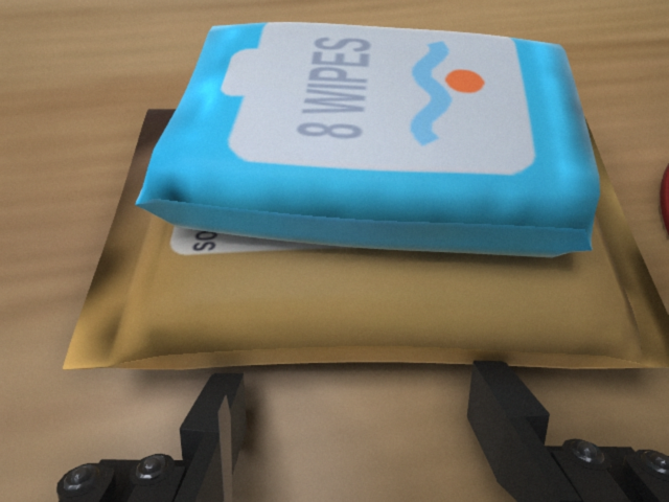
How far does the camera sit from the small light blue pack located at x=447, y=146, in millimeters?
The distance between the camera and the small light blue pack located at x=447, y=146 comes out to 69 mm.
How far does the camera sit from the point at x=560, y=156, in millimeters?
The distance between the camera and the point at x=560, y=156 comes out to 69 mm.
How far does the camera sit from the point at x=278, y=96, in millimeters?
The distance between the camera and the point at x=278, y=96 comes out to 76 mm.
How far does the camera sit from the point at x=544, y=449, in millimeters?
The distance between the camera and the point at x=544, y=449 comes out to 67 mm.
